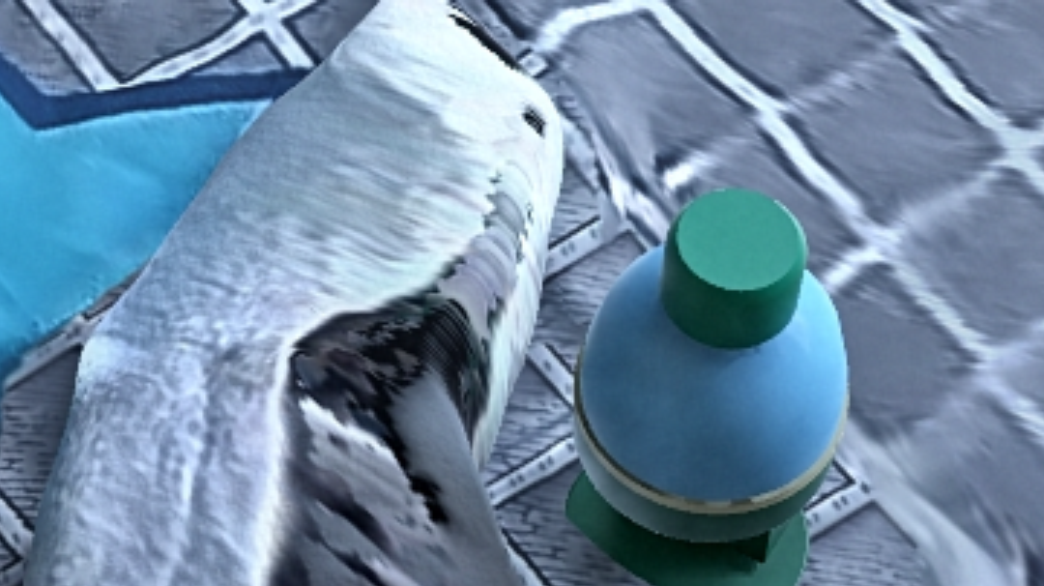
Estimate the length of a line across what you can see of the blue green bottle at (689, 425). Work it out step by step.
True span ≈ 5.4 cm
Endpoints: (574, 405), (835, 452)
Apparent span = √((835 − 574)² + (452 − 405)²) = 265 px
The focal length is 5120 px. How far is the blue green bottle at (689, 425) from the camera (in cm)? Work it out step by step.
Distance from the camera = focal length × true span / apparent span = 5120 × 5.4 / 265 = 104.3 cm
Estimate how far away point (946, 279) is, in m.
1.14
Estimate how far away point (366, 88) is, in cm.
113.4
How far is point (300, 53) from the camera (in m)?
1.17
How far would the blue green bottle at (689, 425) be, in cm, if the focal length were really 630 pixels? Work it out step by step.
Distance from the camera = focal length × true span / apparent span = 630 × 5.4 / 265 = 12.8 cm
